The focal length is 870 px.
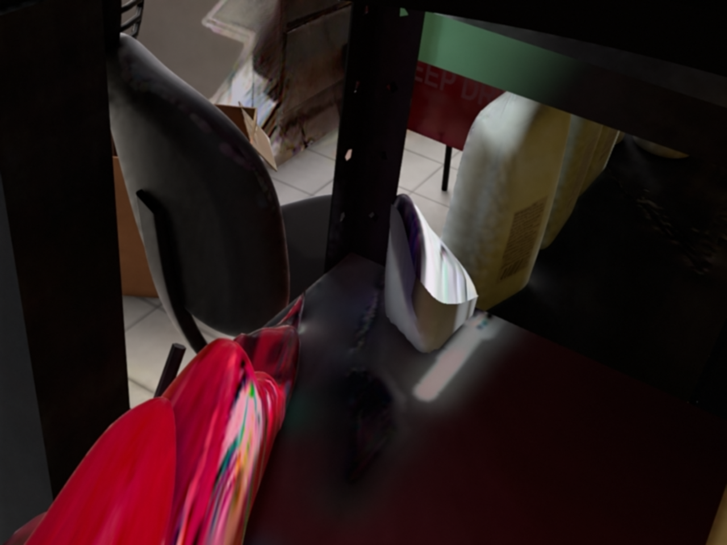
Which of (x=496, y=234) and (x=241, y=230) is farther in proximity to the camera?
(x=241, y=230)

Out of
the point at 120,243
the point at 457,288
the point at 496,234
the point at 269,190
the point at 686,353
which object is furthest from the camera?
the point at 120,243

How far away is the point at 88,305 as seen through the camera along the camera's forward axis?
3.266ft

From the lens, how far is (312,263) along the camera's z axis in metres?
1.394

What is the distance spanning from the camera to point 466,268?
0.751 meters

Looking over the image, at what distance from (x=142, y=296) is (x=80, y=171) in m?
1.191

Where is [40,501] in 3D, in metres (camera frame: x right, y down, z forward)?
(-0.411, 0.291, 1.110)

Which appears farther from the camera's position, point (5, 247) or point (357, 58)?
point (5, 247)

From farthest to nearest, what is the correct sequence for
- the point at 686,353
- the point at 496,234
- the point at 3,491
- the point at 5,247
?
the point at 3,491 > the point at 5,247 > the point at 686,353 > the point at 496,234

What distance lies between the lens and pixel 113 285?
1021 millimetres

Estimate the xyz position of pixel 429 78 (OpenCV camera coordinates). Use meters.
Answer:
(0.136, -0.402, 1.810)

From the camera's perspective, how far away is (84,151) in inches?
35.01

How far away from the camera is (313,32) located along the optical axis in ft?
7.973

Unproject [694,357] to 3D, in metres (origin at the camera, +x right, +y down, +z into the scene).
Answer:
(0.298, 0.077, 0.785)

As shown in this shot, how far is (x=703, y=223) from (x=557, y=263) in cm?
21.2

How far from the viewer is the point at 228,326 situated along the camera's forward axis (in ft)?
3.546

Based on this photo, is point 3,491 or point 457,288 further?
point 3,491

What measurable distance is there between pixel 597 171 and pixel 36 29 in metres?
0.615

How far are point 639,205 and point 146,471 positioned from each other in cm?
74.2

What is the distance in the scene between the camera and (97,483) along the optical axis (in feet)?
1.278

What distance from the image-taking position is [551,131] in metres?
0.719

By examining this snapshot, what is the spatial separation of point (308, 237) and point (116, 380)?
1.485 feet

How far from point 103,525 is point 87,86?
0.582 m
